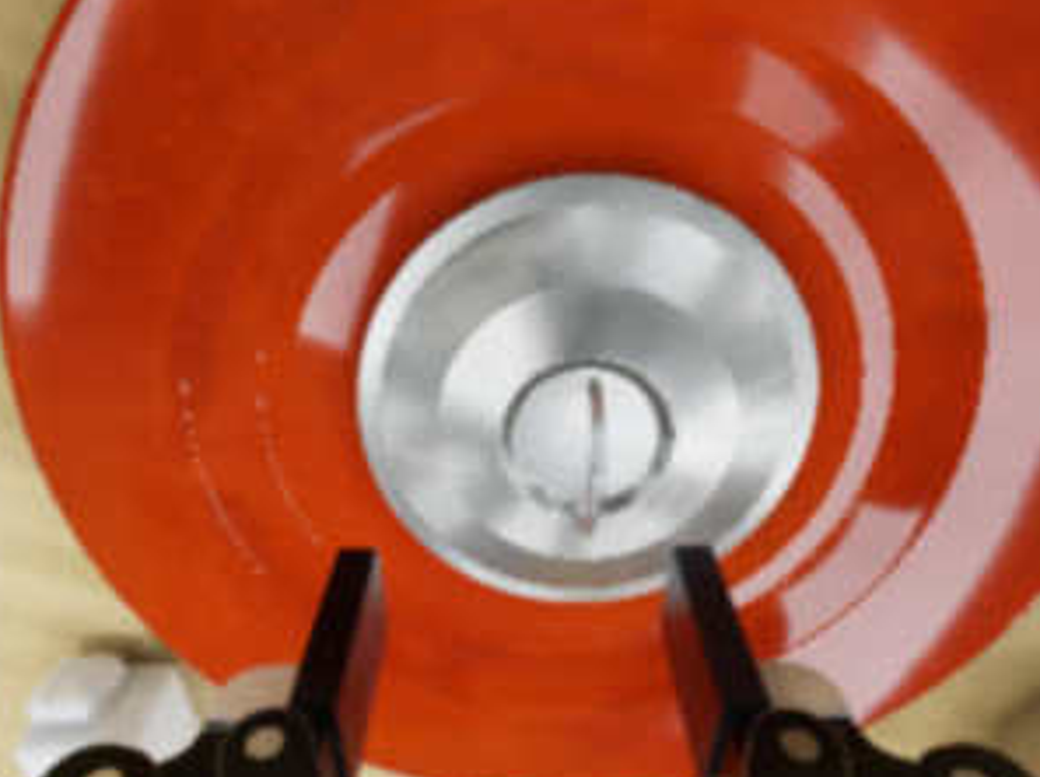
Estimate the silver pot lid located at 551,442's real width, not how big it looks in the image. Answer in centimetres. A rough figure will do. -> 11cm wide.
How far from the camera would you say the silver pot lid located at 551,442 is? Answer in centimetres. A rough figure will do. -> The silver pot lid located at 551,442 sits about 17cm away.
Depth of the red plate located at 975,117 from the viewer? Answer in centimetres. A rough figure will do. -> About 13cm from the camera.
